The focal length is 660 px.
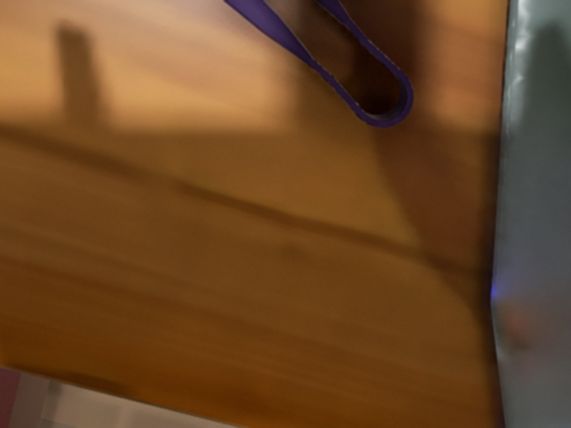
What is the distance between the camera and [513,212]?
14.8 centimetres

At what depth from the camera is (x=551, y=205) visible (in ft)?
0.48

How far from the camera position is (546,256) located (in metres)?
0.15

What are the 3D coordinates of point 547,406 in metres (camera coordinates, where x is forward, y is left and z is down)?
(0.165, -0.065, 0.048)

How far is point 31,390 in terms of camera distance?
811mm

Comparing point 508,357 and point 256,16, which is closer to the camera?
point 256,16

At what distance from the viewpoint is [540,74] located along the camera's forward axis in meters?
0.14

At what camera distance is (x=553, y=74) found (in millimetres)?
137

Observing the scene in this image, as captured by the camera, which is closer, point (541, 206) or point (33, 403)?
point (541, 206)

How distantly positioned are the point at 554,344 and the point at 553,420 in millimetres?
22

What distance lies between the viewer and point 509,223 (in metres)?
0.15

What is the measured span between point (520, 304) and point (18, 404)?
0.71 meters

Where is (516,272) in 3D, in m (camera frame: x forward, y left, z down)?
(0.153, -0.053, 0.014)

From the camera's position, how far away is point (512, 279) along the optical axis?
15.3cm

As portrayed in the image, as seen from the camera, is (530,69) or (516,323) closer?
(530,69)

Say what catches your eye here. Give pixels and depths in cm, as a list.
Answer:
- purple thread snips [280,34]: 12.7 cm
